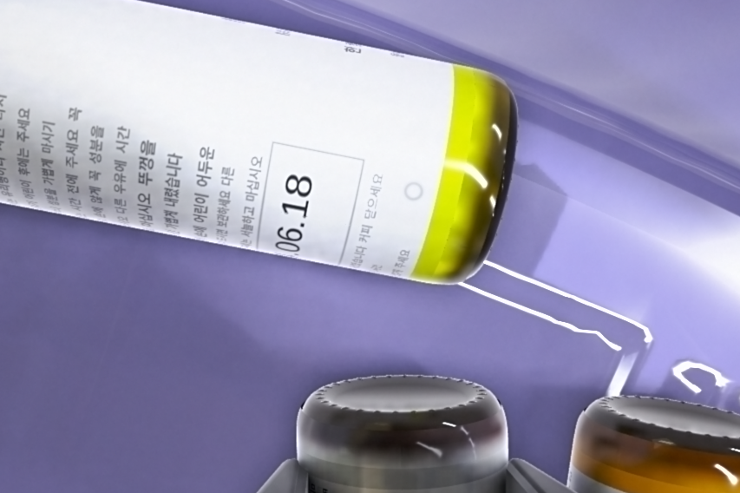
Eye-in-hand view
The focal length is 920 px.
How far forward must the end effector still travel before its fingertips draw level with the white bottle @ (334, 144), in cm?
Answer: 1.2
